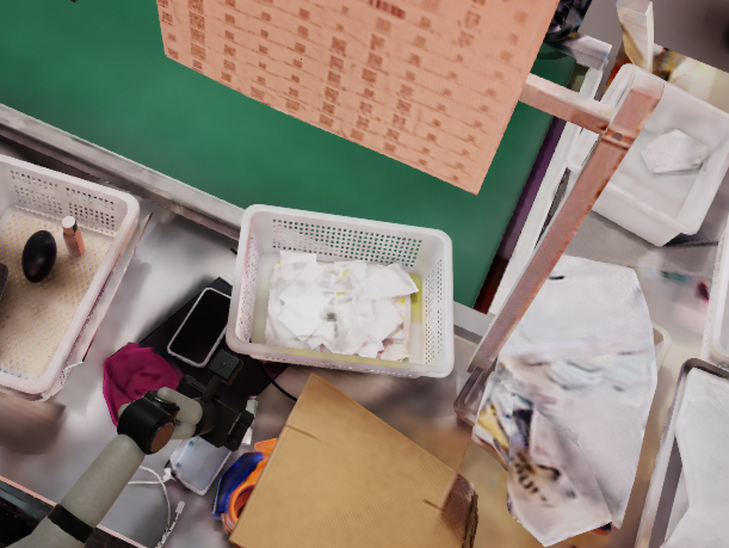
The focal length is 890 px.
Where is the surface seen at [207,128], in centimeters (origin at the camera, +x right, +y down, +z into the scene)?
(-34.0, -31.5, 192.7)

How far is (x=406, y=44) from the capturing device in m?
1.085

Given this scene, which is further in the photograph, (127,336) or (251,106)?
(251,106)

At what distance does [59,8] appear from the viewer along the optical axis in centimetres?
204.2

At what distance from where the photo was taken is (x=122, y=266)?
1.575 m

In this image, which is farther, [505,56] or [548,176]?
[548,176]

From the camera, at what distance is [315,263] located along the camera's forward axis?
1.719 m

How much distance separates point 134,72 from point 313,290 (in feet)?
2.288

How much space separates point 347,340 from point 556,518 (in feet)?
1.570

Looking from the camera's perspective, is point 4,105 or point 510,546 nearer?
point 510,546

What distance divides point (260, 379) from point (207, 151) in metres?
0.546

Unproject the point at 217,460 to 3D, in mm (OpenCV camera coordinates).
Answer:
(-250, 317, 1518)

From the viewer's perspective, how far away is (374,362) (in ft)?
5.099

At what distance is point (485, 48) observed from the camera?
1037 mm

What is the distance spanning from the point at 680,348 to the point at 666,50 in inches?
34.22

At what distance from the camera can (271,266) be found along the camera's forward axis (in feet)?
5.741

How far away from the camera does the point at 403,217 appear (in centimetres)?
187.7
